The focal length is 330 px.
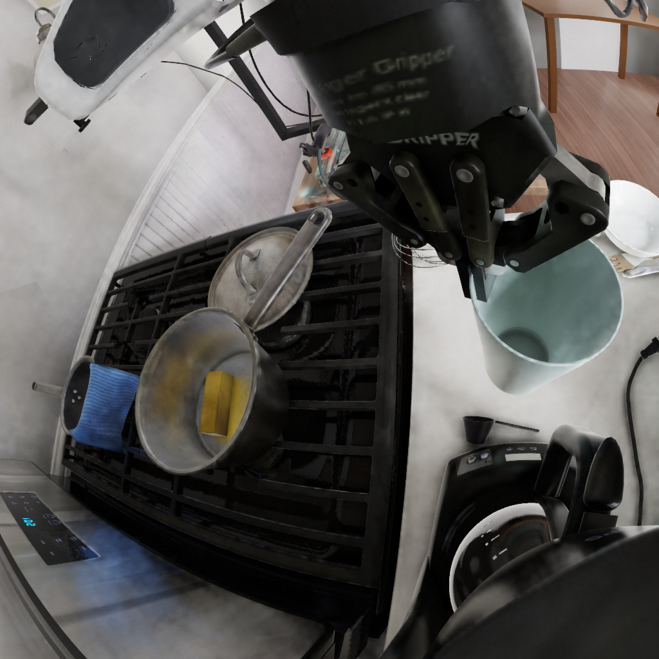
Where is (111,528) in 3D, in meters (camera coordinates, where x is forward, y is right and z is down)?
(0.316, -0.290, 0.264)

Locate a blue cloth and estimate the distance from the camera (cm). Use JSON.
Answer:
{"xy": [101, 405], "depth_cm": 44.6}

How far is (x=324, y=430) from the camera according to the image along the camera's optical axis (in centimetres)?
42.8

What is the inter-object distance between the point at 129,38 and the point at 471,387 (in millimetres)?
387

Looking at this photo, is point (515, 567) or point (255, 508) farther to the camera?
point (255, 508)

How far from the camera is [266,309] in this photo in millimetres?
348

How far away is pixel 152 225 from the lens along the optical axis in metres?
0.979

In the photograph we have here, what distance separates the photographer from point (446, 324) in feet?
1.274

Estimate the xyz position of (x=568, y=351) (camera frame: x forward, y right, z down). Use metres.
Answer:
(0.189, 0.168, 0.016)

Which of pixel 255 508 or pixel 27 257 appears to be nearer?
pixel 255 508

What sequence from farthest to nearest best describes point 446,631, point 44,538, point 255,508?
point 255,508 > point 44,538 > point 446,631

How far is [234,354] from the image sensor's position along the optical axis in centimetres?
44.8

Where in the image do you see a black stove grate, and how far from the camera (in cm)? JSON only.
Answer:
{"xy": [380, 517], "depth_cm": 29.6}

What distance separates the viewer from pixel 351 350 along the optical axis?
0.432 m

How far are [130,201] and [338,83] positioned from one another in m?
1.119

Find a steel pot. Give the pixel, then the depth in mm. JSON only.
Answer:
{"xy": [217, 337], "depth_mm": 417}

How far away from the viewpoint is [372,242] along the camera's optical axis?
1.606 ft

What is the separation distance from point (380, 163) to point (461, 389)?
0.961 feet

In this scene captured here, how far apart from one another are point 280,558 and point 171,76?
1601 mm

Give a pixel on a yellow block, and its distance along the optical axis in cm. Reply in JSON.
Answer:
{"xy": [213, 393], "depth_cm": 40.2}

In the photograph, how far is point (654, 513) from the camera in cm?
19.0
